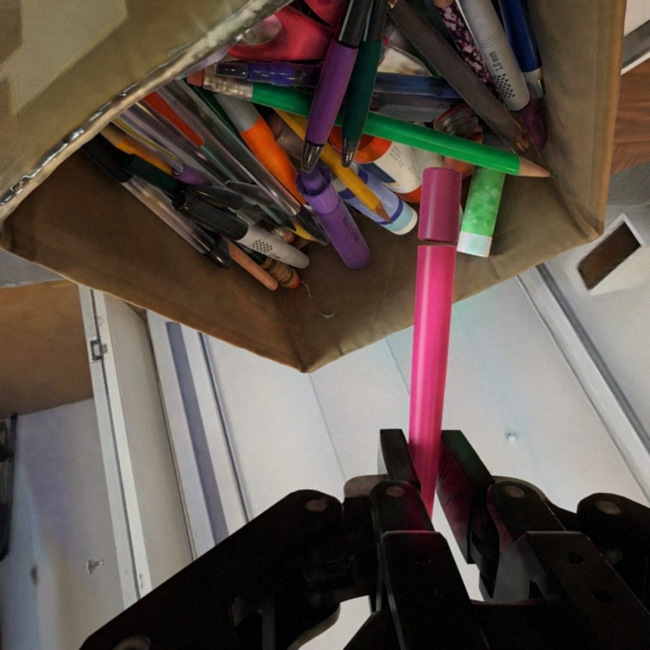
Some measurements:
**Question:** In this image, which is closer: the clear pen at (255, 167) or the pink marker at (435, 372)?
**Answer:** The pink marker.

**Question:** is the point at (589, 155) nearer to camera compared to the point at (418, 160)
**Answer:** Yes.

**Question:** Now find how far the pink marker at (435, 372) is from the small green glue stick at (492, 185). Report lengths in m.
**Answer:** 0.198m.

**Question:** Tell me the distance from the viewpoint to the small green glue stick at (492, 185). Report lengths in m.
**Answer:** 0.307m.

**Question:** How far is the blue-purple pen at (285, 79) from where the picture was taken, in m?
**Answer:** 0.199m.

